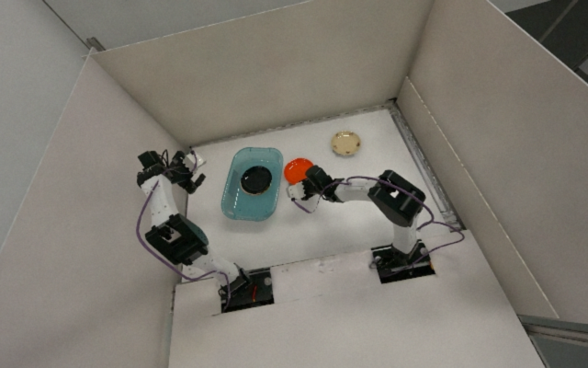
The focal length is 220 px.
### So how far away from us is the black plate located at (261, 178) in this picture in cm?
Roughly 104.0 cm from the viewpoint.

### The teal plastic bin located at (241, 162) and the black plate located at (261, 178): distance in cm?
Straight line: 14.6 cm.

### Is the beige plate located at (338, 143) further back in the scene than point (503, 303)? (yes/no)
yes

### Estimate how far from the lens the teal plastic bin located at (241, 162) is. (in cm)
The depth is 109.0 cm.

